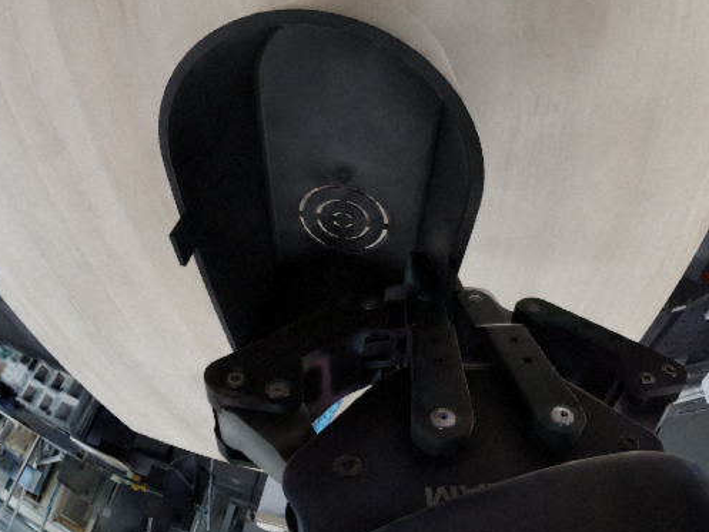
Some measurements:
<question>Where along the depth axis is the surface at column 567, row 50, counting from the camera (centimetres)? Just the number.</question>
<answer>14.6</answer>
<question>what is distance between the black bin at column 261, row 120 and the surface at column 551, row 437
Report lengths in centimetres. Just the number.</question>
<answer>15.4</answer>
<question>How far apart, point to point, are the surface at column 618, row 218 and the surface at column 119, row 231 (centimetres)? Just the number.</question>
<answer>35.3</answer>
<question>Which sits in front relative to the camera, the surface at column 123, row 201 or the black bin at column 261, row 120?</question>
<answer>black bin at column 261, row 120</answer>
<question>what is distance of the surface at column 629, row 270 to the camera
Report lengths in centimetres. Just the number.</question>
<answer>22.9</answer>
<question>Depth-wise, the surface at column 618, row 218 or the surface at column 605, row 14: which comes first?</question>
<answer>surface at column 605, row 14</answer>
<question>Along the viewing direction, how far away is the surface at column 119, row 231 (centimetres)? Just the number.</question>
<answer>29.4</answer>
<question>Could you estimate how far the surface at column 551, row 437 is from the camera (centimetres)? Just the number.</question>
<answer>7.1</answer>
